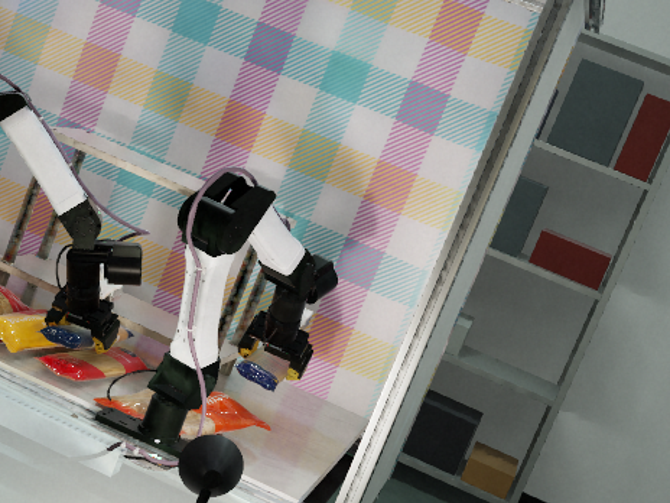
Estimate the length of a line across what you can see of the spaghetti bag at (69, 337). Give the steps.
Actual span ≈ 8.2 cm
Edge pixels: (44, 337), (92, 337)
Span in the image = 92 - 44 = 48 px
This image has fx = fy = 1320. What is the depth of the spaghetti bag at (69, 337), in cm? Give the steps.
Depth = focal length * actual span / span in the image = 1320 * 8.2 / 48 = 225.5 cm
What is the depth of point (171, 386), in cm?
206.7
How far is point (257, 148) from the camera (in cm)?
281.1
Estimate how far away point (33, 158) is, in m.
2.150
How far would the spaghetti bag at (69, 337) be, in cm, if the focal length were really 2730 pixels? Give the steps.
Depth = focal length * actual span / span in the image = 2730 * 8.2 / 48 = 466.4 cm
